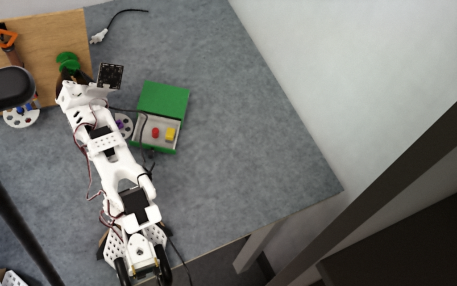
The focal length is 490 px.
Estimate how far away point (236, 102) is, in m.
1.05
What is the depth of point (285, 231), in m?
1.37
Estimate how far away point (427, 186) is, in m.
0.41
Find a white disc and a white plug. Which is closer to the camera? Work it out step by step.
White disc: pixel (22, 124), depth: about 88.9 cm
White plug: pixel (96, 37), depth: about 105.2 cm
Compare the depths: 88.9 < 105.2
Closer: white disc
